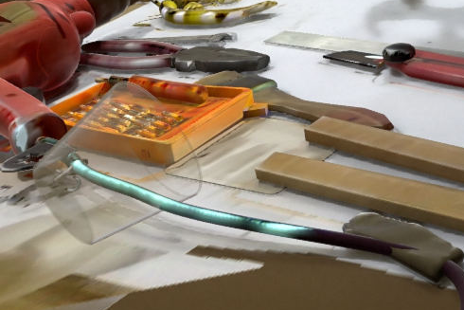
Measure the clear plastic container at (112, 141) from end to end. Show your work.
Physical size ≈ 9.0 cm
Edge pixels: (65, 230), (175, 120)
Apparent size = √((175 − 65)² + (230 − 120)²) = 156 px
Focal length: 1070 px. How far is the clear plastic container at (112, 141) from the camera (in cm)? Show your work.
Depth = focal length × physical size ÷ apparent size = 1070 × 9.0 ÷ 156 = 61.7 cm
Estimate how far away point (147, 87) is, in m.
0.77
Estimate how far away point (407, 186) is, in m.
0.59
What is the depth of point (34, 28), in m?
0.82
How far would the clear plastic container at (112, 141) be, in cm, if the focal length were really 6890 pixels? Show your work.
Depth = focal length × physical size ÷ apparent size = 6890 × 9.0 ÷ 156 = 397.5 cm
